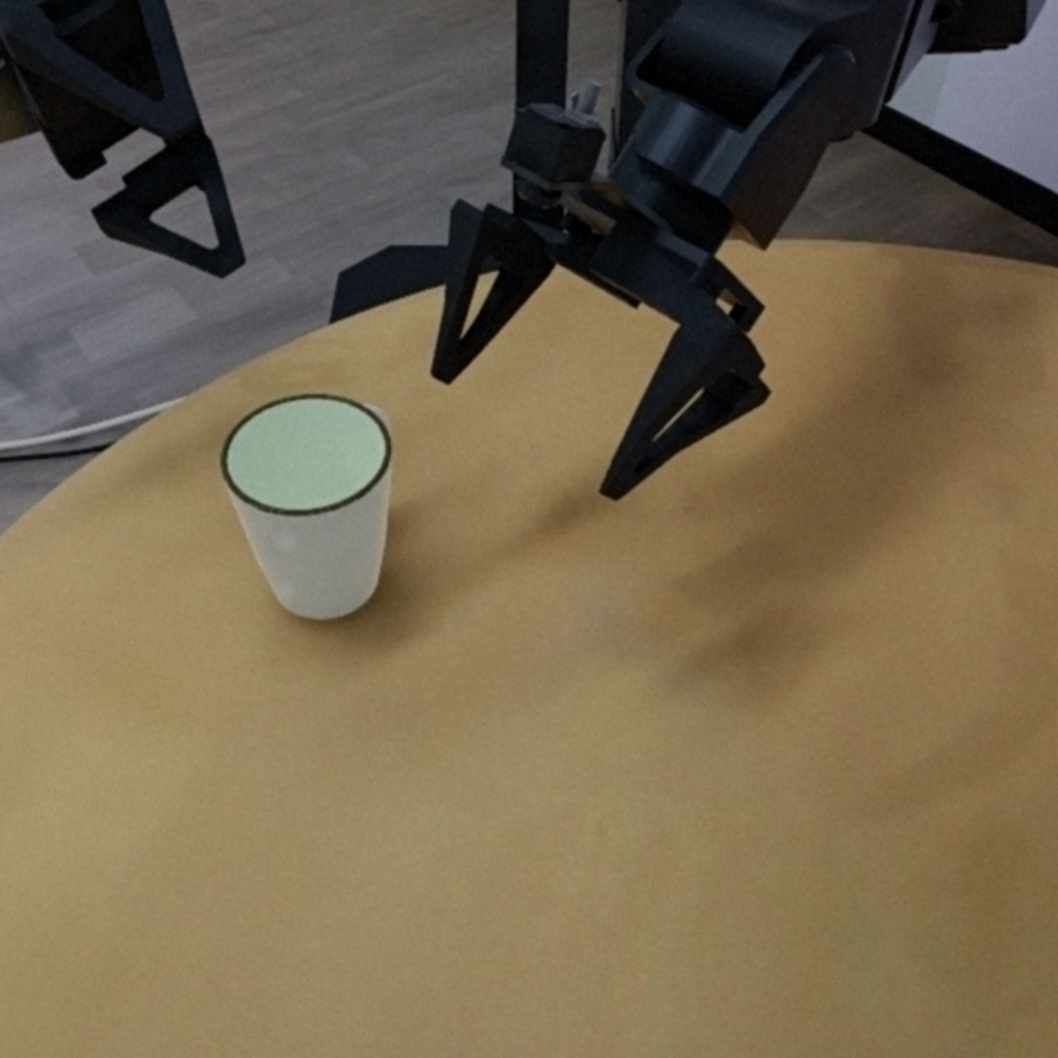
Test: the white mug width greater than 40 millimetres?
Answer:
Yep.
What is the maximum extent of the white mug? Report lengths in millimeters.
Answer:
108 millimetres.
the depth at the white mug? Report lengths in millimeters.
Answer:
640 millimetres.
